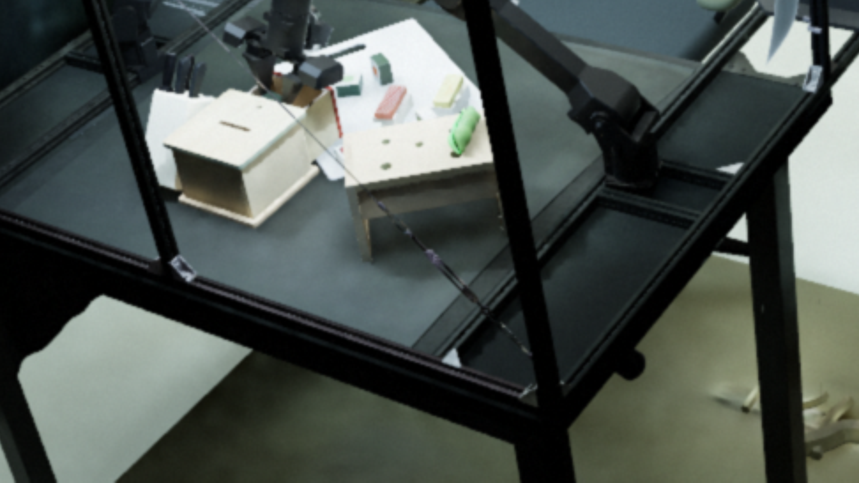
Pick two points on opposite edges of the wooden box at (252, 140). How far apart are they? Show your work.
True size ≈ 18.5 cm
Endpoints: (219, 97), (294, 194)
Size in the image = sqrt((294 - 219)^2 + (194 - 97)^2) = 123 px
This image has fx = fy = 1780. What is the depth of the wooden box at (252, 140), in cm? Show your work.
Distance from the camera = focal length * true size / size in the image = 1780 * 18.5 / 123 = 267.7 cm
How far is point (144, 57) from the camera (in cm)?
287.8
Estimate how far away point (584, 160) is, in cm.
250.9
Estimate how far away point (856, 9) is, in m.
2.663
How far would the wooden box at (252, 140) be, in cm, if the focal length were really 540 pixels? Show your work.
Distance from the camera = focal length * true size / size in the image = 540 * 18.5 / 123 = 81.2 cm
